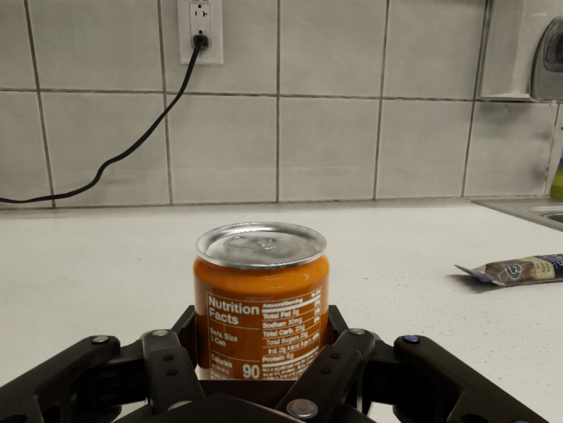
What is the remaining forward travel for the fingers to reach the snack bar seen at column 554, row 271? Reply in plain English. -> In the gripper's forward direction, the gap from the tips to the snack bar seen at column 554, row 271 measures 18.8 cm.
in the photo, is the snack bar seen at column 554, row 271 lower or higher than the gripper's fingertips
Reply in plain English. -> In the photo, the snack bar seen at column 554, row 271 appears higher than the gripper's fingertips.
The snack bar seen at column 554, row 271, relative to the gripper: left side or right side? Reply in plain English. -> Horizontally, the snack bar seen at column 554, row 271 is offset from the gripper to the right.
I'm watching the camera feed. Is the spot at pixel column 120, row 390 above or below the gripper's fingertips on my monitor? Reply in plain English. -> In the picture, the spot at pixel column 120, row 390 is below the gripper's fingertips.
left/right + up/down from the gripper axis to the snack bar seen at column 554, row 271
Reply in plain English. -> The sideways and vertical offset from the gripper's axis to the snack bar seen at column 554, row 271 is 28.3 cm right and 1.9 cm down.
